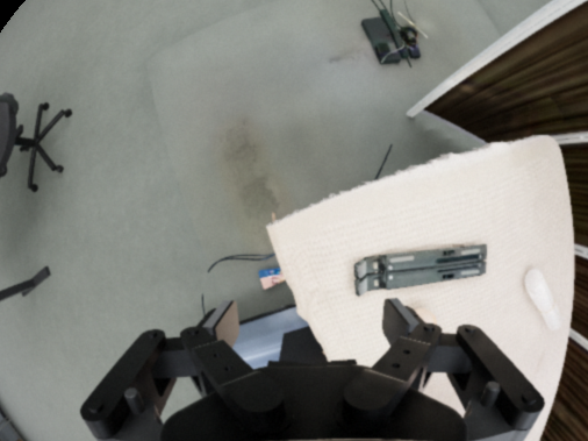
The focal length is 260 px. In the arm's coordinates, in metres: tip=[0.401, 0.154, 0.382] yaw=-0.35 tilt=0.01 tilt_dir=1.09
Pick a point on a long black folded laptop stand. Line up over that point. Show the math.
Long black folded laptop stand: at (393, 277)
Where the gripper would land: (308, 240)
Offset right in the image ≈ 0.147 m
Offset up in the image ≈ -0.065 m
Image right, in the arm's axes = (cos(yaw), sin(yaw)) = (cos(-0.35), sin(-0.35)) = (0.939, -0.343)
Image up, in the arm's axes = (-sin(yaw), cos(yaw)) = (0.343, 0.939)
Move = offset right × image right + offset up × image up = 0.147 × (0.939, -0.343) + (-0.065) × (0.343, 0.939) = (0.116, -0.111) m
New position = tip + move = (0.401, 0.154) + (0.116, -0.111) = (0.517, 0.043) m
Distance to move = √(0.116² + (-0.111)²) = 0.161 m
Lined up before moving (within 0.02 m)? 0.161 ≥ 0.02, so no
